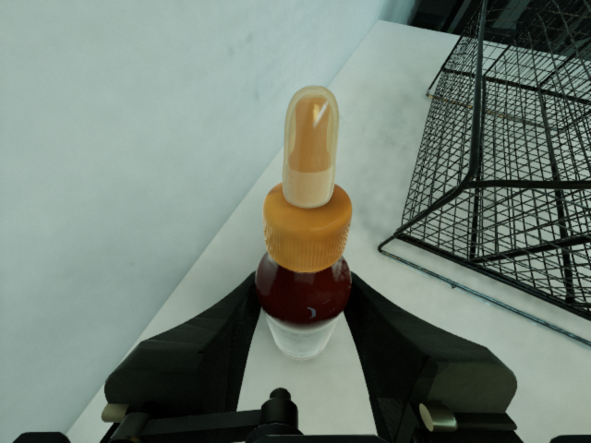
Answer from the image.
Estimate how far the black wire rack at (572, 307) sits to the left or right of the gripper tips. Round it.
That's 8 in right.
